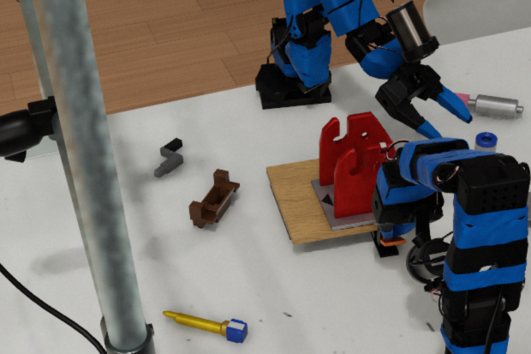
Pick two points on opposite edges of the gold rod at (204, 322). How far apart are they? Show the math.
Actual span ≈ 9.6 cm
Edges: (162, 312), (247, 333)
Apparent span = √((247 - 162)² + (333 - 312)²) = 88 px
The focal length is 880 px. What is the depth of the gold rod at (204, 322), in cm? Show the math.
Distance from the camera = focal length × actual span / apparent span = 880 × 9.6 / 88 = 96.0 cm
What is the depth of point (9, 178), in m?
1.169
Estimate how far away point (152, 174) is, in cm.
115.6
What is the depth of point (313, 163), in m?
1.100
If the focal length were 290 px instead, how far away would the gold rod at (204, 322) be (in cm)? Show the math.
Distance from the camera = focal length × actual span / apparent span = 290 × 9.6 / 88 = 31.6 cm
